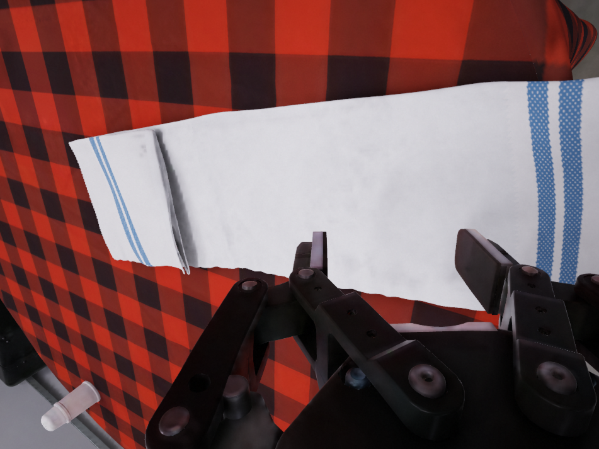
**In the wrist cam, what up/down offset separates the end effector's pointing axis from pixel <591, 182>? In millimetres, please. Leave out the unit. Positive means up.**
27

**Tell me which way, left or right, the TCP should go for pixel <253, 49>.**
left

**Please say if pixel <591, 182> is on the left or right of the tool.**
right

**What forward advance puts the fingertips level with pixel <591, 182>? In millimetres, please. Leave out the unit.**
13

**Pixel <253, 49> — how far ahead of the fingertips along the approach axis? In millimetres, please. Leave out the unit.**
110

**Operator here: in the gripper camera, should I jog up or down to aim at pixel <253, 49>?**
up

